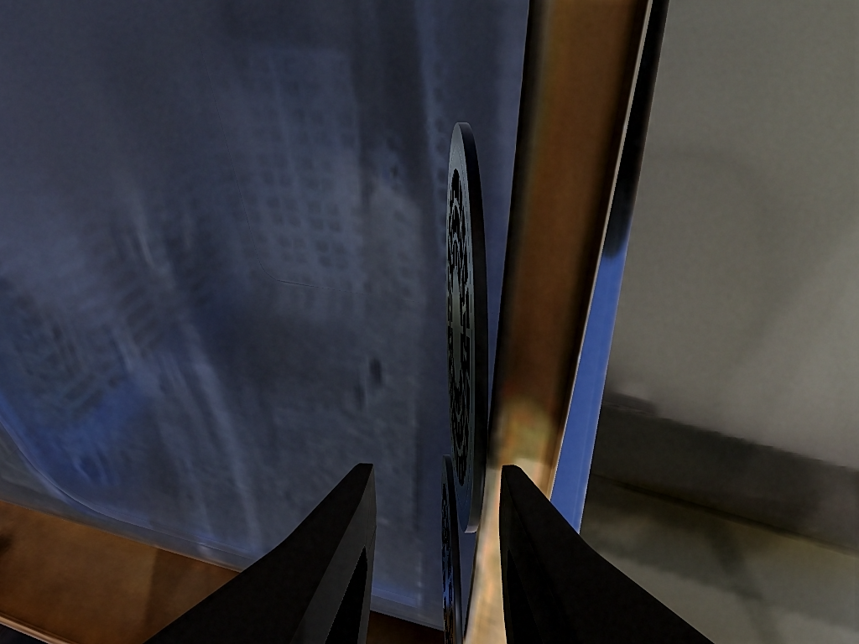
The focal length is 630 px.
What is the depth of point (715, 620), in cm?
70.5
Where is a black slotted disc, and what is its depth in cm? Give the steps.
Pixel: (461, 258)
Edges: (467, 122), (467, 532)
Size in pixels = 532 − 122 = 410 px
Real size ≈ 8.8 cm
Depth = focal length × real size / size in pixels = 630 × 8.8 / 410 = 13.5 cm
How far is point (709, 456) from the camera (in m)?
0.56
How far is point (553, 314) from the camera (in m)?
0.11
